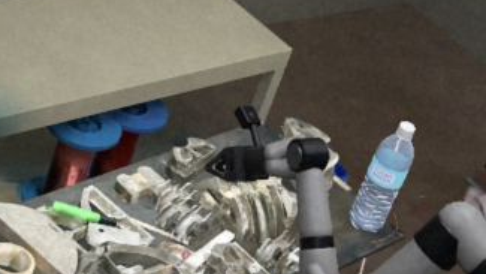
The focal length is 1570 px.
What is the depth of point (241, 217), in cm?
318.2
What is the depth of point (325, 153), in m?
2.88
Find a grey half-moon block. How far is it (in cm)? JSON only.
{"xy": [48, 243], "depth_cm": 294.1}
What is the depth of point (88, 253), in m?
2.95
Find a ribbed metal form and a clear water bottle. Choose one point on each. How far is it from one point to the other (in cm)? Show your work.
Ribbed metal form: at (195, 228), depth ≈ 316.3 cm
Clear water bottle: at (388, 174), depth ≈ 326.3 cm
Gap in the image plane ≈ 42.0 cm
Depth gap = 326.3 - 316.3 = 10.0 cm
Distance = √(gap in the image plane² + depth gap²) = √(42.0² + 10.0²) = 43.2 cm
